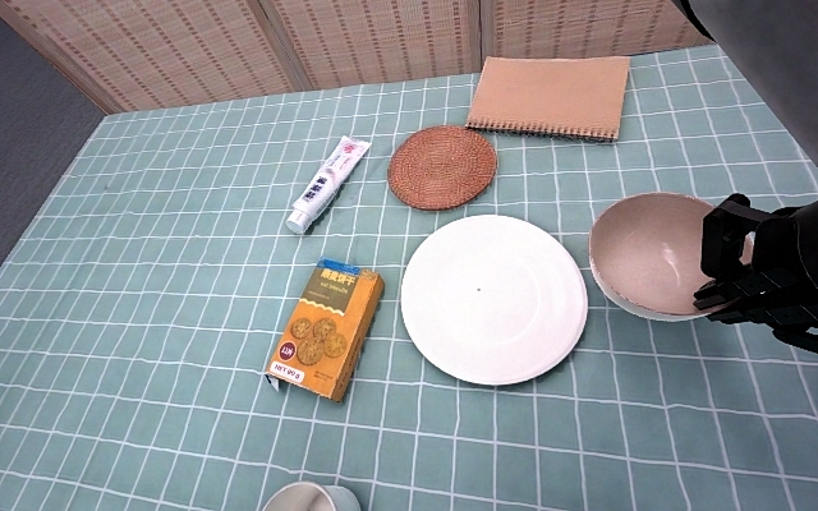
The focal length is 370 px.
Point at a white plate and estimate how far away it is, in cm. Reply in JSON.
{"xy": [499, 305], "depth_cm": 42.0}
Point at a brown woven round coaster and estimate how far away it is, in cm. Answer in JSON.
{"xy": [419, 162], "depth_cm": 54.1}
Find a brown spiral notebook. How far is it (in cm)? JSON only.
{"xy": [540, 83], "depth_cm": 55.8}
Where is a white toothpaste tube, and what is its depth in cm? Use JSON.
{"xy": [344, 159], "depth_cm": 56.9}
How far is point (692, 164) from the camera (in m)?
0.457
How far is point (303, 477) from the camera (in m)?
0.380
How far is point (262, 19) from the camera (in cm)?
86.3
